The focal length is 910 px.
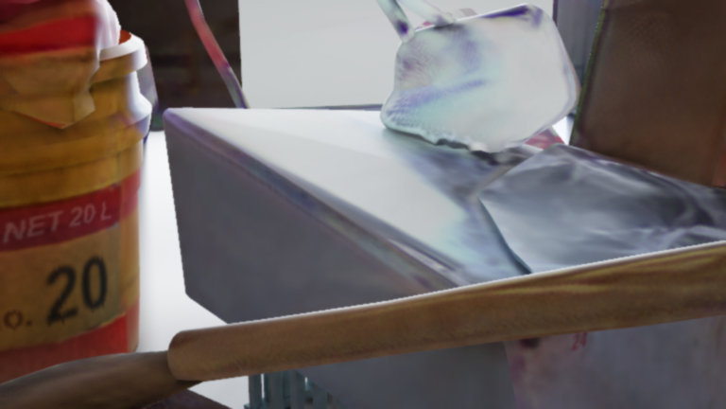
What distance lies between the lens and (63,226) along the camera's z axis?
3.114 feet

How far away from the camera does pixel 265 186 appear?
2.597 feet

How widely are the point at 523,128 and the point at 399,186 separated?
143mm

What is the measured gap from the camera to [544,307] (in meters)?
0.542

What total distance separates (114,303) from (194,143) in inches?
10.44

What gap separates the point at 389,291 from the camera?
681mm

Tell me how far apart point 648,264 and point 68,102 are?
59.2cm

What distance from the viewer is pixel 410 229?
2.332 ft

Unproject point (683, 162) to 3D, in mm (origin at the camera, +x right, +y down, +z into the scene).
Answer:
(281, -37, 796)

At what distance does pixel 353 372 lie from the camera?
0.746 meters

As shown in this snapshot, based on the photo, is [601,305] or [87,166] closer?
[601,305]

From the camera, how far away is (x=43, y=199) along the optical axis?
920 millimetres

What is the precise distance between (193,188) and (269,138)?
0.095m

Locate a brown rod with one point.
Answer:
[454,311]

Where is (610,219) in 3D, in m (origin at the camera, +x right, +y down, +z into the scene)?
(0.188, 0.011, 0.691)

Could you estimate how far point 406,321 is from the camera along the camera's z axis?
23.51 inches

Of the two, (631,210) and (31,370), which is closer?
(631,210)

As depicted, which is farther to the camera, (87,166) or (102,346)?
(102,346)
